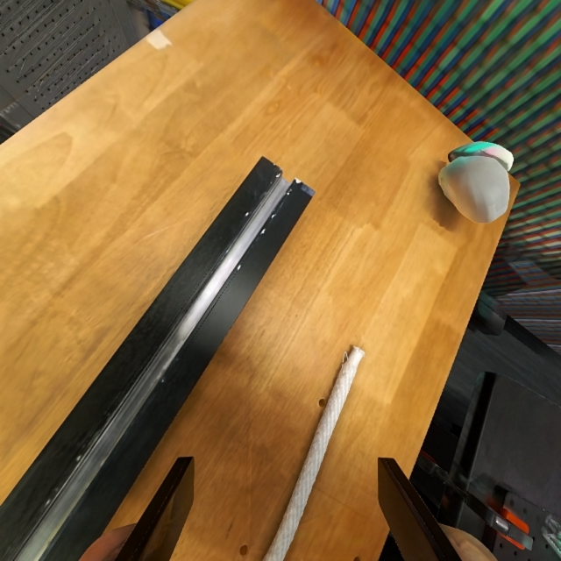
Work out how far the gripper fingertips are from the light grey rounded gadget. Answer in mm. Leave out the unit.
369
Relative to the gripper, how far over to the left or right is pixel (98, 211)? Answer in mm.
202 left
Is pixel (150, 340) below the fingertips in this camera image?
no
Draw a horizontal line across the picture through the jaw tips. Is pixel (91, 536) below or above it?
below
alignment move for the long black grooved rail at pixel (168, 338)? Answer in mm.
98 left; 43 up
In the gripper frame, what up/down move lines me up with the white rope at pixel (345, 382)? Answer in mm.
26 down
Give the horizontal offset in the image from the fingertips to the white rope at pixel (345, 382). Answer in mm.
74 right
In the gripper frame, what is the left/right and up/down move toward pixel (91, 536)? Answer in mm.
136 left; 88 down
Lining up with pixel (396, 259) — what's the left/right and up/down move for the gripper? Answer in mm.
169 right; 127 up
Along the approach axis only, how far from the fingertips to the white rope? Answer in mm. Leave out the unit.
137
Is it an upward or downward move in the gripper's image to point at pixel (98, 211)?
up
